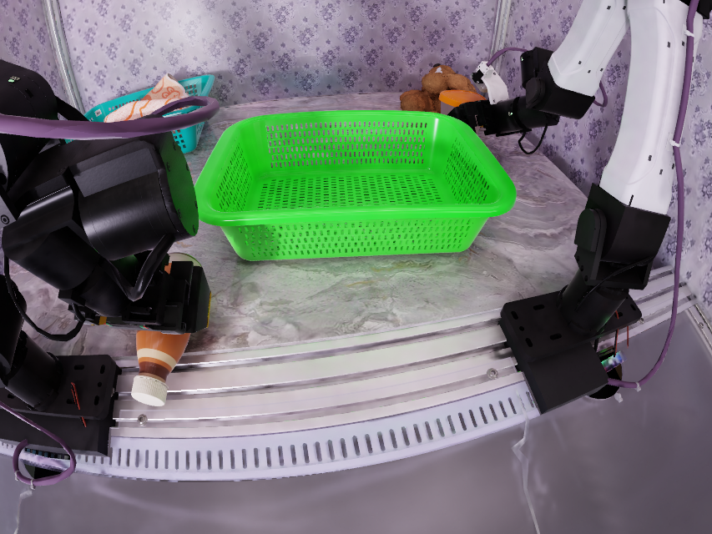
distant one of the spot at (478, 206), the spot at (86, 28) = The spot at (86, 28).
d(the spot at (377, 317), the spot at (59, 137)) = 318mm.
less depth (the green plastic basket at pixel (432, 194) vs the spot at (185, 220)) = The spot at (185, 220).
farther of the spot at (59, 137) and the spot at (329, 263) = The spot at (329, 263).
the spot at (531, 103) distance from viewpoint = 392mm.
